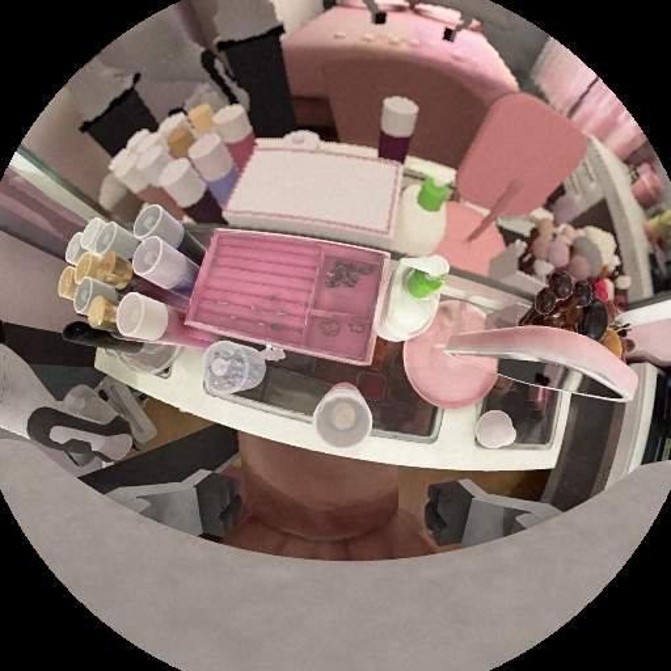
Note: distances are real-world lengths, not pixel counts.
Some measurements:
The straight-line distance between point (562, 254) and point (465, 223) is 120 millimetres.
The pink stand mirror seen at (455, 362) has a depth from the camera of 372 millimetres.
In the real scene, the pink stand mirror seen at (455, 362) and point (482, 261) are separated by 171 millimetres, point to point.
